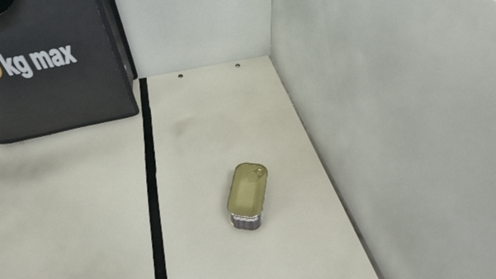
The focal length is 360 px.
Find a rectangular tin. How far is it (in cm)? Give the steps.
Position in the image: (241, 198)
Edges: (242, 229), (251, 162)
Span in the image = sqrt((251 - 242)^2 + (229 - 162)^2) = 68 px
Physical span: about 10.8 cm
Depth = focal length * physical span / span in the image = 360 * 10.8 / 68 = 57.2 cm
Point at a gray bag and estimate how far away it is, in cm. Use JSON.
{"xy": [40, 11], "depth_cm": 55.7}
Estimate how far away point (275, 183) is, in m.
0.64
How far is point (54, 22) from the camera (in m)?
0.57
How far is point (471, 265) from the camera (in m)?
0.33
